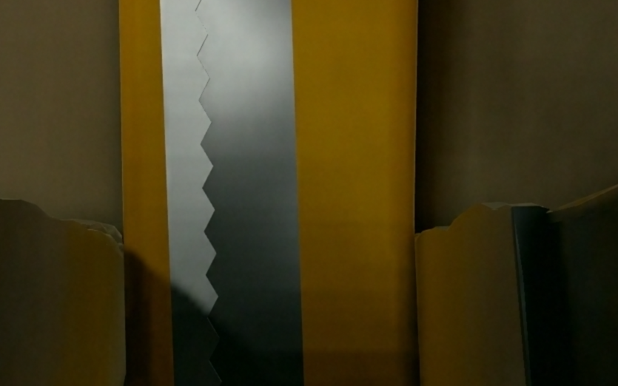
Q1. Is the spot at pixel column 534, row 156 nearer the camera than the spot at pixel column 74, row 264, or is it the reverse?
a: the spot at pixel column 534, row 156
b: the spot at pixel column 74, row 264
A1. b

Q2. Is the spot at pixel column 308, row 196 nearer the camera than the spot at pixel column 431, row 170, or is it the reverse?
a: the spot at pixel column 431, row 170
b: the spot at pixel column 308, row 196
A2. b

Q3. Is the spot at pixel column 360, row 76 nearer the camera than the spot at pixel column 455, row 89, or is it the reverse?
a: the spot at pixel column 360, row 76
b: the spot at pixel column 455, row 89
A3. a

